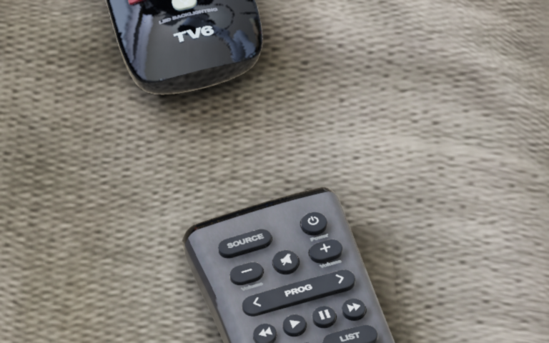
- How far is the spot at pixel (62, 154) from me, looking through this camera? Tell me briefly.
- Looks like 681 millimeters.
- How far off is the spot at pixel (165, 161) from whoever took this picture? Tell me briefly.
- About 682 millimeters from the camera.
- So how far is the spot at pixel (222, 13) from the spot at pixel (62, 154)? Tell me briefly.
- The distance is about 72 millimeters.
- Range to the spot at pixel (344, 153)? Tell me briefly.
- Around 682 millimeters.
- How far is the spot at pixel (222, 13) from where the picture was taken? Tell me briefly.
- Estimated at 680 millimeters.
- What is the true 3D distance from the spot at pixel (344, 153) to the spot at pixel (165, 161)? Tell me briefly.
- About 60 millimeters apart.
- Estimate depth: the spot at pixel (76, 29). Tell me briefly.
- 707 millimeters.
